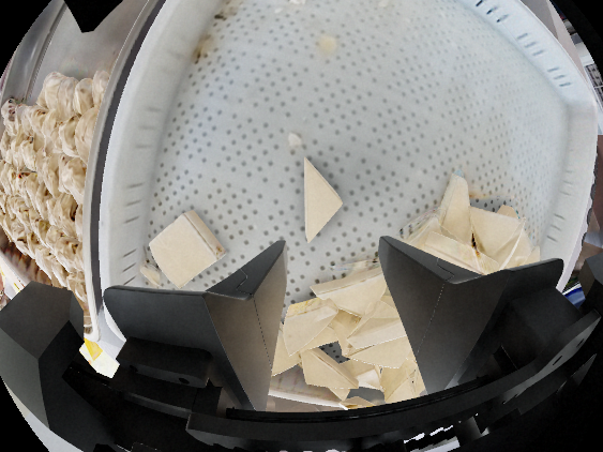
Which is nearest the camera out of the spot at (83,301) and the spot at (514,60)? spot at (514,60)
Could you tell me how far apart the square tofu block located at (182,254) and the spot at (501,191) really are (inches)? Just the number. 12.0
Which is farther out, the square tofu block located at (182,254) or the spot at (272,449)? square tofu block located at (182,254)
With the spot at (512,312) as zero, what's the depth of the spot at (504,144) (inches)? Just the number. 5.1
Depth of the spot at (501,191) from the viewer (inches)? Just the number. 7.0
Estimate the camera's range to the spot at (305,282). Measure in inches. Just the number. 7.9
